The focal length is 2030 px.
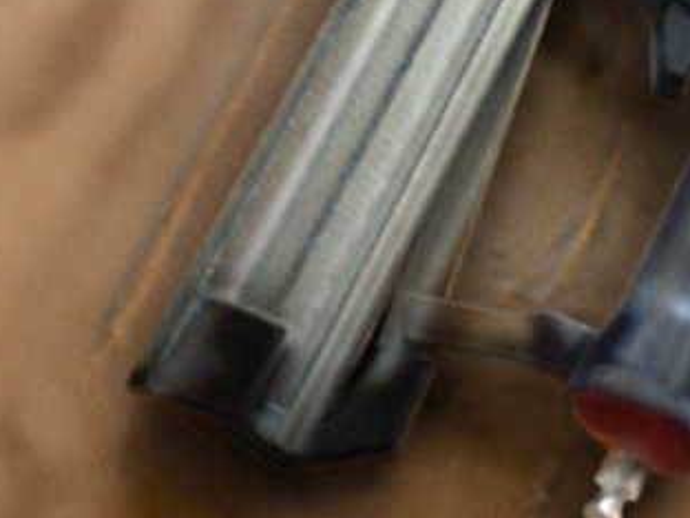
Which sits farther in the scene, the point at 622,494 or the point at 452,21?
the point at 452,21

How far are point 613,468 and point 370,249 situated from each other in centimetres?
9.0

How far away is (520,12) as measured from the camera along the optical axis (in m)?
0.58

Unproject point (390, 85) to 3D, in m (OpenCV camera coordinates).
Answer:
(0.013, -0.050, 0.580)

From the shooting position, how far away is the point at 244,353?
21.47 inches

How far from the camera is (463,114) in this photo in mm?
572

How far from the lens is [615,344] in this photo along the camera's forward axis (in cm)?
53.4

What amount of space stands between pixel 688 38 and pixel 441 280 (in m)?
0.10

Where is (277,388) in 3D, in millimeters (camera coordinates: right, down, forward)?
(-18, 35, 550)

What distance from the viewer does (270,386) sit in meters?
0.55

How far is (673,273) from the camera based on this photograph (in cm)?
54.0

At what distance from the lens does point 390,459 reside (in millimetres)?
557

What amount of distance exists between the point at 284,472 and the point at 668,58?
15.8 cm

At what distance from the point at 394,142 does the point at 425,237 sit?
28mm

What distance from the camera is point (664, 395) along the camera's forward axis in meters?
0.52

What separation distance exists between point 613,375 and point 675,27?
0.362 feet

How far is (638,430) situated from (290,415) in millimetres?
93

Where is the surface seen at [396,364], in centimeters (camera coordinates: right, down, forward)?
(1.4, 2.8, 55.4)

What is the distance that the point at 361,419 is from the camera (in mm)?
549
